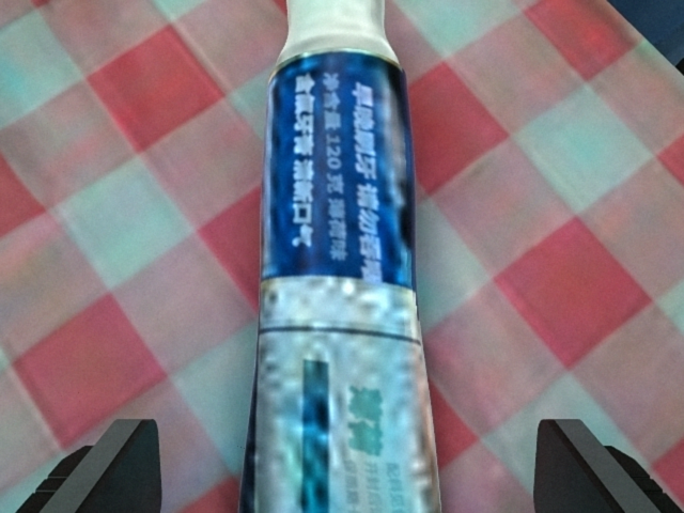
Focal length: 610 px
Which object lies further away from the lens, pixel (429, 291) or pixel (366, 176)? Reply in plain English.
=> Pixel (429, 291).
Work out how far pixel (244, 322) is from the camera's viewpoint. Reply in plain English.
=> That's 16.5 centimeters.
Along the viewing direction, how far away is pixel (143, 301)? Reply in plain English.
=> Close to 16.7 centimeters.
